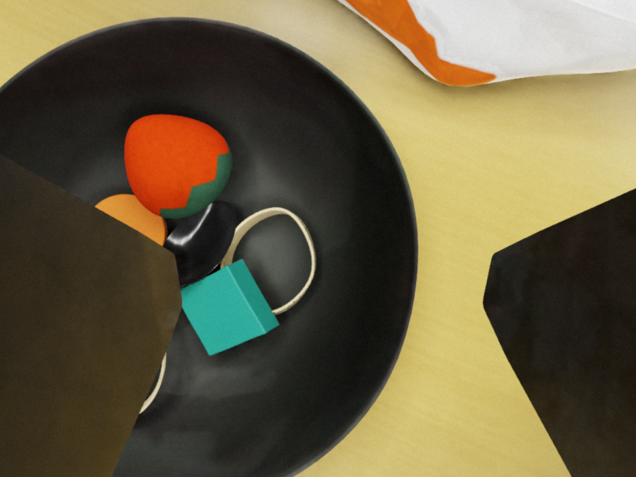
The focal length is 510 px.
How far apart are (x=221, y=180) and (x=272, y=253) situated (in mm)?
47

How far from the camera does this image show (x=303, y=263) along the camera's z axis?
234 millimetres

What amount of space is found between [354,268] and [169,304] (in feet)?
0.463

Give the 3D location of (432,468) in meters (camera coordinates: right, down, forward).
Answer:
(0.052, 0.105, 0.235)

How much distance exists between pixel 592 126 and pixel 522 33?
6.9cm

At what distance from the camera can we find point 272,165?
0.771ft

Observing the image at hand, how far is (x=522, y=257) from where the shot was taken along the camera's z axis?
0.256 ft

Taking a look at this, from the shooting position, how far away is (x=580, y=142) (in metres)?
0.254

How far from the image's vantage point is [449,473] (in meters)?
0.235

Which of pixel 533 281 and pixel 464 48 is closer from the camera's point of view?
pixel 533 281

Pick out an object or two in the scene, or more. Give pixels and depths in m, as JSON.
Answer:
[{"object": "red toy strawberry", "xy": [178, 166], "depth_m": 0.195}, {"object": "teal block", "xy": [228, 294], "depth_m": 0.210}]

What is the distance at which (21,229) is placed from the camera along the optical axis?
0.045m

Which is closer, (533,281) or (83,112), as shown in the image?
(533,281)

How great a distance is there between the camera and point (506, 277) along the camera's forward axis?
0.277 ft

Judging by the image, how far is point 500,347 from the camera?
24.2 cm

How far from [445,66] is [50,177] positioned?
0.599 feet

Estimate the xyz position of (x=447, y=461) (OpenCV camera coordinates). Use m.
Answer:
(0.059, 0.102, 0.236)

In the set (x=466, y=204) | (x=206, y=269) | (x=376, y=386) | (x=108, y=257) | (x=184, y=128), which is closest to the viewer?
(x=108, y=257)
